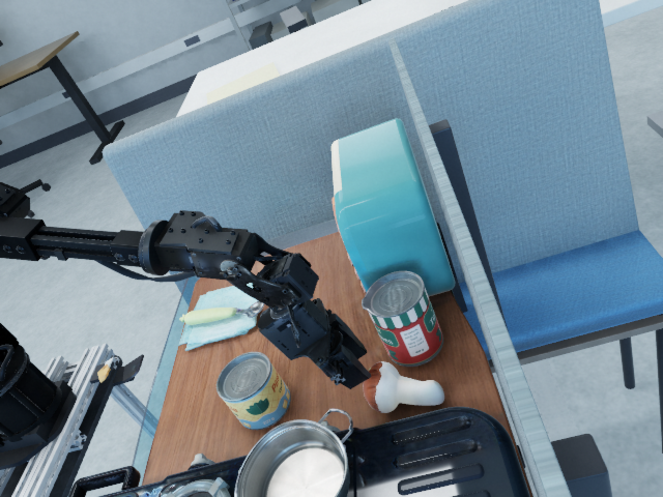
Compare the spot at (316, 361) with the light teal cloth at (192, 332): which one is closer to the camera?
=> the spot at (316, 361)
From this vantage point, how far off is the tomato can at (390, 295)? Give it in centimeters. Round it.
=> 60 cm
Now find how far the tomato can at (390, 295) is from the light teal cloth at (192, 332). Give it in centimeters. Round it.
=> 34 cm
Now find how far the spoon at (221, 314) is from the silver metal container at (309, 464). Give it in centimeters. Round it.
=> 34 cm
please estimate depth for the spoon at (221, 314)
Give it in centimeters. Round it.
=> 78 cm
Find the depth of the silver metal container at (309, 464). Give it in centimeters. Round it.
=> 49 cm
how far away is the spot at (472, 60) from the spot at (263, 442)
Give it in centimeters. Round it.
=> 61 cm
